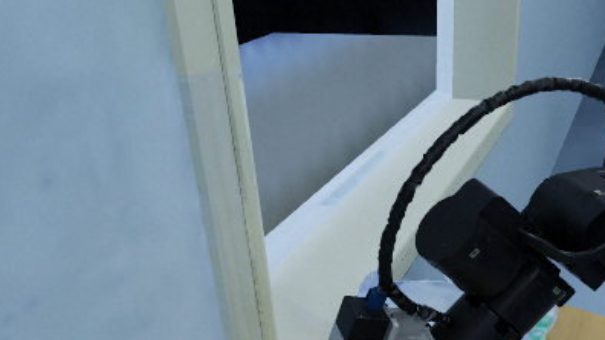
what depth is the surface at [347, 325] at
approximately 42.8cm
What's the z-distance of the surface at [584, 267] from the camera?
approximately 42.2cm
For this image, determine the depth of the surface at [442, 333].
approximately 46.4cm
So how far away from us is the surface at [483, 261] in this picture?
approximately 41.1cm
